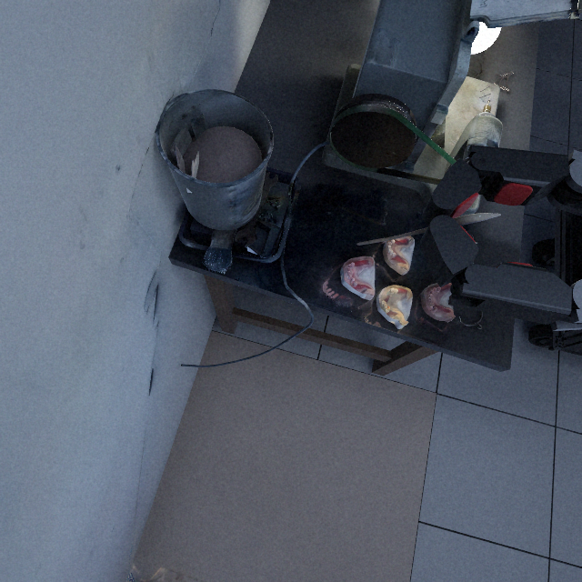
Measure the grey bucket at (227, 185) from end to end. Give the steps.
Actual size ≈ 20.3 cm
Endpoints: (191, 90), (253, 216)
Size in the image = sqrt((253 - 191)^2 + (216 - 90)^2) = 140 px
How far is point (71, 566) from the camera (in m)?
0.703
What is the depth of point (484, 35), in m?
0.733
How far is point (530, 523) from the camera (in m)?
1.313
